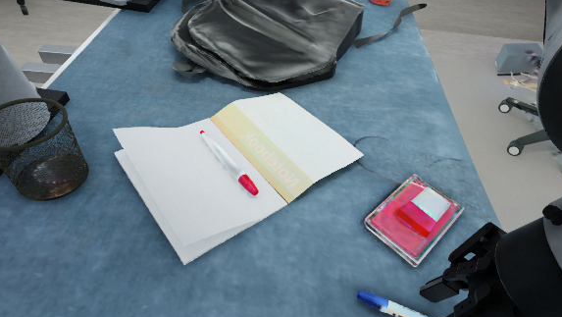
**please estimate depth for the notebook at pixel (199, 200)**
roughly 44.4 cm

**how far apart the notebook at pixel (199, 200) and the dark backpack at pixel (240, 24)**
roughly 43.5 cm

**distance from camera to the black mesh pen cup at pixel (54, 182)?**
roughly 47.7 cm

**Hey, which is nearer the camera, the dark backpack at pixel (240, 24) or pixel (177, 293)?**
pixel (177, 293)

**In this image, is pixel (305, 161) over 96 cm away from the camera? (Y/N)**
N

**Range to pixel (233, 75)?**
roughly 64.9 cm

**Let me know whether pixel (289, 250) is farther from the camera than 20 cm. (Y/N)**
Y

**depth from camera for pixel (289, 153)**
roughly 52.1 cm

